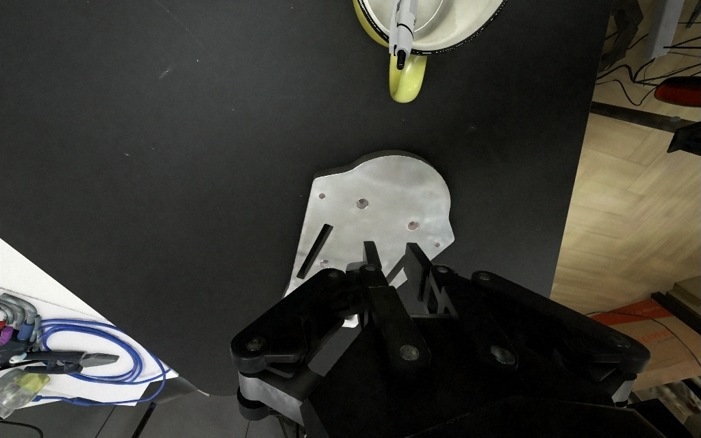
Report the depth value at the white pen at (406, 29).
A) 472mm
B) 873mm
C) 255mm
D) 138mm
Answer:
D
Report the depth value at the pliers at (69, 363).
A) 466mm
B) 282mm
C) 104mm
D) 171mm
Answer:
A
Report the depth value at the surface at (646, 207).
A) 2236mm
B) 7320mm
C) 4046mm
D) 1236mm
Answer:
D
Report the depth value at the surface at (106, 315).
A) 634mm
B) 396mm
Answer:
B
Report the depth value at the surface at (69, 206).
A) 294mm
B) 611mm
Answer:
A
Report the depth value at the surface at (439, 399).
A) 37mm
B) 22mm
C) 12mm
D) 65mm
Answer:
D
